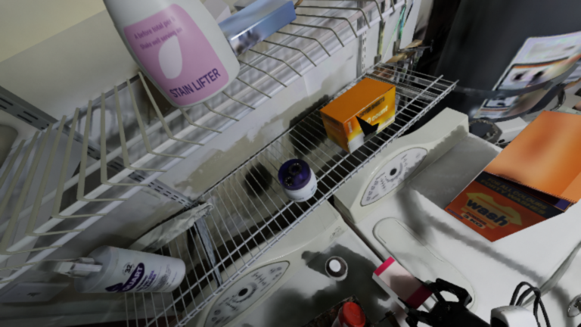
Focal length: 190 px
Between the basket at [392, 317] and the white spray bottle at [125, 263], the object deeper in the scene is the basket.
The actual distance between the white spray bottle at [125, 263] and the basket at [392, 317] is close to 632 mm.
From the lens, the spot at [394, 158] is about 726 mm away.
